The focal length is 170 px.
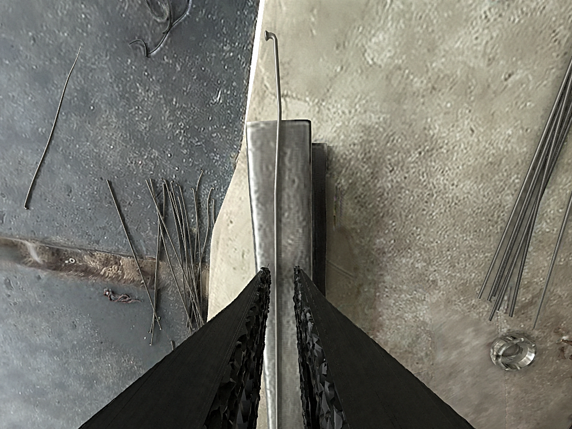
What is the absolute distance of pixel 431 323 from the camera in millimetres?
169

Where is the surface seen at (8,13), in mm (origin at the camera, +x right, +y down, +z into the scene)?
(-346, -251, 212)

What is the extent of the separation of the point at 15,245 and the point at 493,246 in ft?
2.11

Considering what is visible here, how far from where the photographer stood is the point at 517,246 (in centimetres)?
15.2

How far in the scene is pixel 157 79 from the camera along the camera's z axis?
0.755 feet

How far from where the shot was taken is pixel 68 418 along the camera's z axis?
0.35 m

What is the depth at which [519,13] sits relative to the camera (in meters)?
0.12

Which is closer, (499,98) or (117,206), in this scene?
(499,98)

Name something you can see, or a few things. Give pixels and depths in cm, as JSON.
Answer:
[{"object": "single grey metal spoke", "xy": [276, 185], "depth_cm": 9.0}, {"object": "silver ring", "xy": [523, 353], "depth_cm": 16.9}, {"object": "straight spoke", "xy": [525, 254], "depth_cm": 14.8}]

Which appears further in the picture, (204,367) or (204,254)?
(204,254)

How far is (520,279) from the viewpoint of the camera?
152 mm

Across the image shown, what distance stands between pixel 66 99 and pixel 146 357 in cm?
43.8

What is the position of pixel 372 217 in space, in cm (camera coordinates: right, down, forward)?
(7.7, 0.3, 15.1)

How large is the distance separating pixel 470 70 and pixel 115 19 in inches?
15.32

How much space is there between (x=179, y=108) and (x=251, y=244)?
8.90 inches

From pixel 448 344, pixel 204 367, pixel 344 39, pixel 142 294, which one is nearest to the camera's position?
pixel 204 367

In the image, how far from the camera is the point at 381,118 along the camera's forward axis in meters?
0.14

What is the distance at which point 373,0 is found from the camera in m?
0.12
